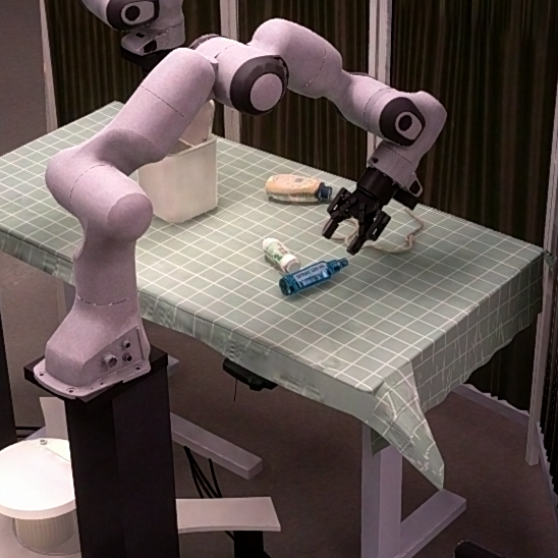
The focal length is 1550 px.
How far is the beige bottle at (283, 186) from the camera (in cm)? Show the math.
Physical span ≈ 11.5 cm
Opposite edges: (265, 185), (317, 190)
Span in pixels = √((317 − 265)² + (190 − 185)²) = 52 px
Distance = focal length × physical span ÷ span in pixels = 1550 × 11.5 ÷ 52 = 342.8 cm
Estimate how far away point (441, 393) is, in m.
2.957
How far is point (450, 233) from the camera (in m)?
3.220
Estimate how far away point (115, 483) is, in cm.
290.0
